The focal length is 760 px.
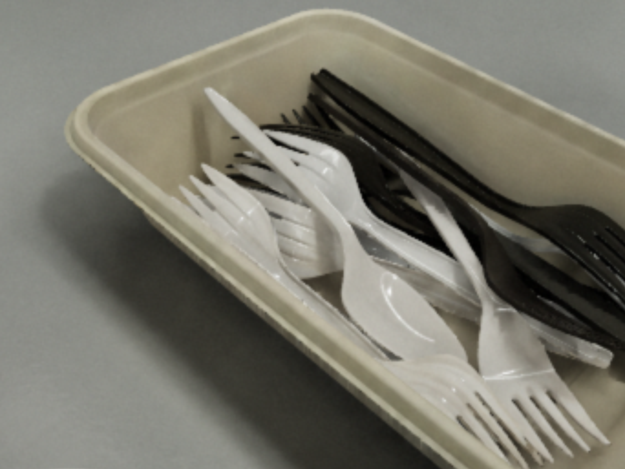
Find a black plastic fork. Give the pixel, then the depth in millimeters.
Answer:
[560,225], 267 millimeters

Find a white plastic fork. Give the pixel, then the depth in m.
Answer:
(499, 336), 0.250 m

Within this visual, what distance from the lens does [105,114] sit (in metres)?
0.274

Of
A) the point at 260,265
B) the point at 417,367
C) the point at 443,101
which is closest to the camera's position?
the point at 417,367

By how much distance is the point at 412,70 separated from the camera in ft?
1.058

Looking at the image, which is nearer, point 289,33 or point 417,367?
point 417,367

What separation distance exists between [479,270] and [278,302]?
0.281 feet

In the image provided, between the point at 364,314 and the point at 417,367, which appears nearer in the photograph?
the point at 417,367

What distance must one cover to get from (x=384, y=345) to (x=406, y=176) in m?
0.081

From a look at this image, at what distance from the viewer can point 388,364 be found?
0.780 feet

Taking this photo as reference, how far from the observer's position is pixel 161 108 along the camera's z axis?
11.49 inches

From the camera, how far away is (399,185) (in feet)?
1.011

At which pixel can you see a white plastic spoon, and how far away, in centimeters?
[419, 323], 26.4 centimeters

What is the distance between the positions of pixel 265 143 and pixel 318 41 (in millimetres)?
81

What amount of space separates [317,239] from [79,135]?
8.9 cm

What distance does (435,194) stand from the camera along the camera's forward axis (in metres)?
0.291

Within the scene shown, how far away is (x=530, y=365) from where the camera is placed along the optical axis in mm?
250

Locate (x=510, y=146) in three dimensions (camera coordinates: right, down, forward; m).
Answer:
(0.078, -0.035, 0.300)

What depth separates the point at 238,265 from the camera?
0.700 ft

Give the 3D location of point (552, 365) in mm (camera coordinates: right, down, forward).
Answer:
(80, 44, 258)
